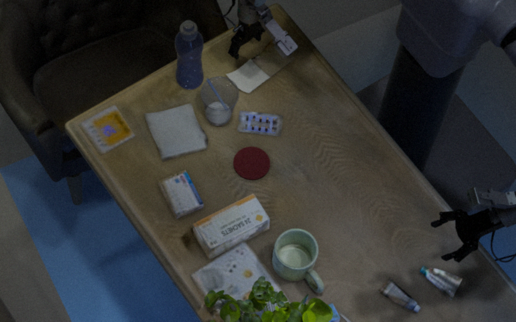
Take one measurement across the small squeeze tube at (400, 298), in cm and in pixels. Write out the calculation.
Real span ≈ 9.1 cm
Edges: (383, 284), (413, 309)
Apparent span = √((413 − 383)² + (309 − 284)²) = 39 px
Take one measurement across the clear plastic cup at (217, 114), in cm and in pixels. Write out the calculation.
Real span ≈ 6.4 cm
Edges: (205, 114), (231, 115)
Apparent span = √((231 − 205)² + (115 − 114)²) = 26 px
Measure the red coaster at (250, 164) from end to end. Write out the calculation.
Real span ≈ 8.8 cm
Edges: (233, 163), (269, 163)
Apparent span = 269 − 233 = 36 px
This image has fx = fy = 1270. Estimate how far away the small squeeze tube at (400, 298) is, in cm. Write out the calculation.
Depth = focal length × real span / apparent span = 1270 × 9.1 / 39 = 296.3 cm
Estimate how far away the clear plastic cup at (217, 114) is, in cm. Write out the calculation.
Depth = focal length × real span / apparent span = 1270 × 6.4 / 26 = 312.6 cm
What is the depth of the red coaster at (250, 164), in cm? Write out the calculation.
Depth = focal length × real span / apparent span = 1270 × 8.8 / 36 = 310.4 cm
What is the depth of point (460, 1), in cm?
267.7
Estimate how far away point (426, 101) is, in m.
3.133
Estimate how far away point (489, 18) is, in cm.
269.0
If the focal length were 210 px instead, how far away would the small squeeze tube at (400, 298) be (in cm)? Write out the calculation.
Depth = focal length × real span / apparent span = 210 × 9.1 / 39 = 49.0 cm
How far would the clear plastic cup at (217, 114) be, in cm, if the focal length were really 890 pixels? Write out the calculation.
Depth = focal length × real span / apparent span = 890 × 6.4 / 26 = 219.1 cm
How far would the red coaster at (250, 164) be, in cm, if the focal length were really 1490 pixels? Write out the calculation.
Depth = focal length × real span / apparent span = 1490 × 8.8 / 36 = 364.2 cm
